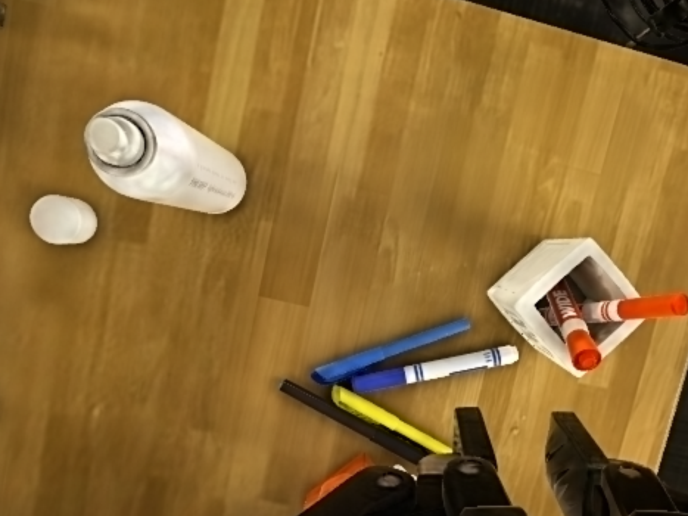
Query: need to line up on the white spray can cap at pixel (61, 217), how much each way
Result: left: 282 mm and up: 55 mm
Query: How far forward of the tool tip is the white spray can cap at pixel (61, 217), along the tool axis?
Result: 242 mm
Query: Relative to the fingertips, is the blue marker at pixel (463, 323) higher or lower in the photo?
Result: higher
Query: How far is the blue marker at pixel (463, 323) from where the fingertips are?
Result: 276 mm
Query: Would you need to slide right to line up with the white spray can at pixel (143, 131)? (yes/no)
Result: no
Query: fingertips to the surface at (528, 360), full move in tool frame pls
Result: right: 64 mm, down: 66 mm and forward: 285 mm
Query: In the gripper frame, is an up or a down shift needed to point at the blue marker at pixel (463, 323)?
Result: down
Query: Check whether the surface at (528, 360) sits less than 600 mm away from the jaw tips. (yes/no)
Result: yes
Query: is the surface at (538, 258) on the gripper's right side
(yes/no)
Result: yes
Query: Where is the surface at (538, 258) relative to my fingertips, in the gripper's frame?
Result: right: 63 mm, up: 24 mm and forward: 257 mm
